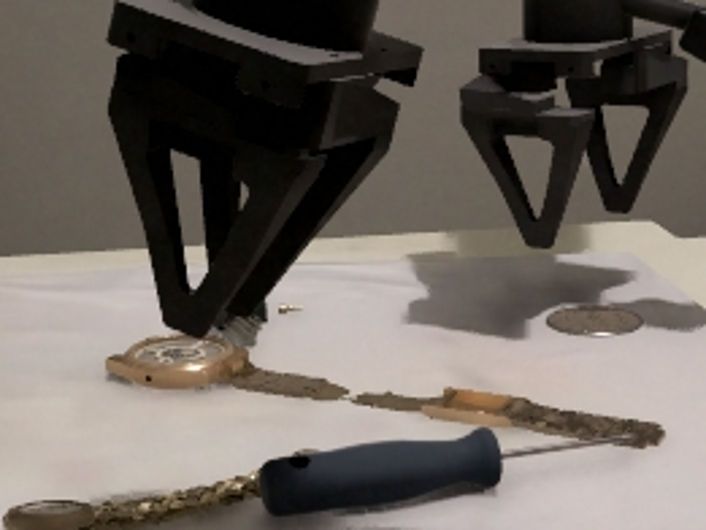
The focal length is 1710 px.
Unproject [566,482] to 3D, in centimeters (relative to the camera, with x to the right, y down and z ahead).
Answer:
(8.8, 9.0, 69.5)

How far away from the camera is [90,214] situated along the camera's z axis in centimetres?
282.2

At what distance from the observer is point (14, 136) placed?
2771 millimetres

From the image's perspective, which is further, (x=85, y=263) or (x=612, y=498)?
(x=85, y=263)

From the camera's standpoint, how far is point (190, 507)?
676mm

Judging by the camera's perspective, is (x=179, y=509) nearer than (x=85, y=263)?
Yes

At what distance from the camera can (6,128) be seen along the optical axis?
276.6 cm

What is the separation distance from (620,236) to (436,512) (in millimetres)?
472

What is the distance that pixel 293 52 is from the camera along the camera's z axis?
50.5cm

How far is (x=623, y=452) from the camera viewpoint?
72.6 cm

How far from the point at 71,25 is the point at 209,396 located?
201.3cm

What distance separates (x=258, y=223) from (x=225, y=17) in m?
0.062

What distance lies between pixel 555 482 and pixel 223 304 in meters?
0.209

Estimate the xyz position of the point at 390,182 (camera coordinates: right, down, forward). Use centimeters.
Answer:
(6.4, -13.8, 288.8)

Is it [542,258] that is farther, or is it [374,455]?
[542,258]

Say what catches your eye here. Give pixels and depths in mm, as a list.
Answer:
- large gold watch (201, 369): 822 mm
- round silver disc (582, 323): 902 mm
- blue handled screwdriver (296, 482): 658 mm
- small gold watch (228, 490): 676 mm

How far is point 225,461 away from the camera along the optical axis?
731 mm

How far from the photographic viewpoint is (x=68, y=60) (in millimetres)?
2755
